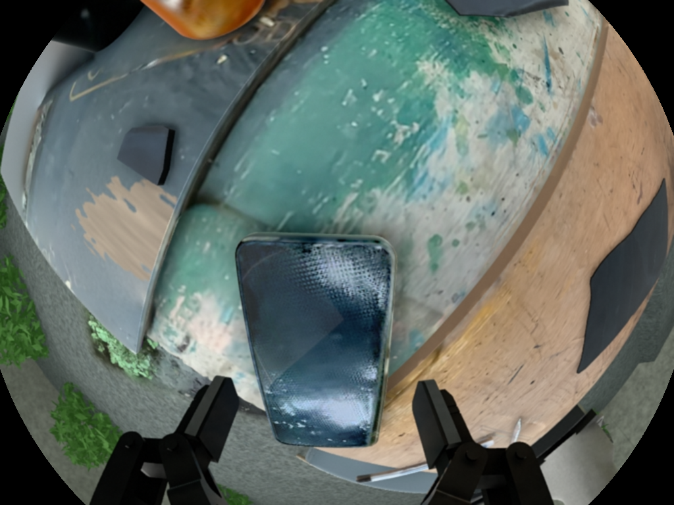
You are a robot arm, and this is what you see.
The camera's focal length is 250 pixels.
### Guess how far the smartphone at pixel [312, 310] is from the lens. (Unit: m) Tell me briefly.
Depth: 0.116 metres.

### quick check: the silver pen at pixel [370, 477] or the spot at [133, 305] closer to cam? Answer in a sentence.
The spot at [133, 305] is closer.

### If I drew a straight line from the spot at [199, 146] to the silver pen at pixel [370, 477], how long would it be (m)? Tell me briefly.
Close to 0.315 metres.

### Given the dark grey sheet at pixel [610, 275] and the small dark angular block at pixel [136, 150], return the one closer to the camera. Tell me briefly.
the small dark angular block

